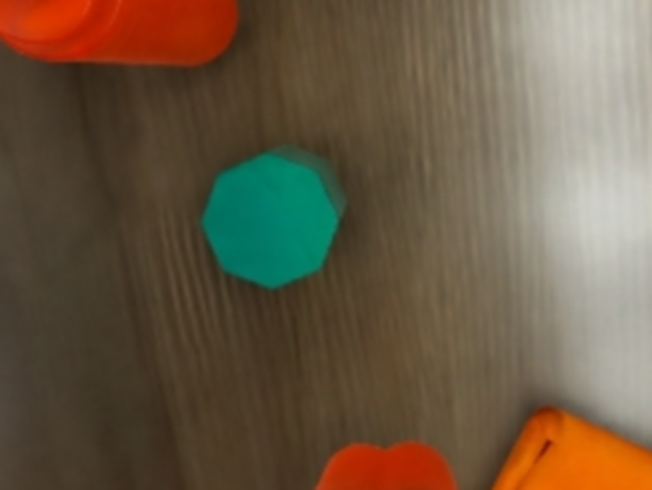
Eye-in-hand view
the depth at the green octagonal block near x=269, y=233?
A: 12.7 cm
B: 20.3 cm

B

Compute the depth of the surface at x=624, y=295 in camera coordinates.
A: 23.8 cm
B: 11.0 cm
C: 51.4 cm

A

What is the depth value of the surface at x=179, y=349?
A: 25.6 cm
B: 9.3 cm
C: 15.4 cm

A

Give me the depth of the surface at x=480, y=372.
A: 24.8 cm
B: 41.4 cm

A

